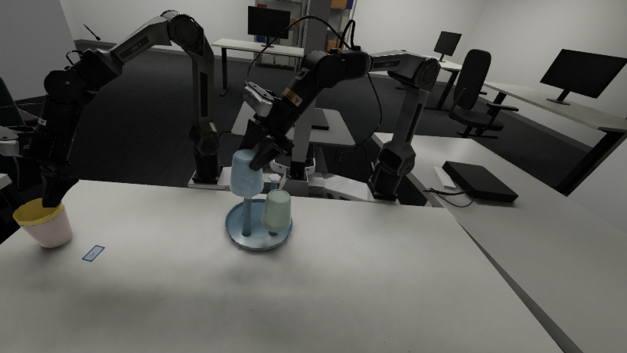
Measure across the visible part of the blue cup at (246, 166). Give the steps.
True size ≈ 10.1 cm
Edge pixels: (246, 149), (246, 197)
Size in the image = 197 - 149 = 48 px
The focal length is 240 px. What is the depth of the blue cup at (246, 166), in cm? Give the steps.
Distance = focal length × true size / size in the image = 240 × 10.1 / 48 = 50.5 cm
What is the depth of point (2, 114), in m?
0.944
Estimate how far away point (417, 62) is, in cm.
50.1
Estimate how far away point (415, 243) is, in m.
0.661
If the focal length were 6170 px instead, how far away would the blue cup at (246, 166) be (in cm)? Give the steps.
Distance = focal length × true size / size in the image = 6170 × 10.1 / 48 = 1298.3 cm
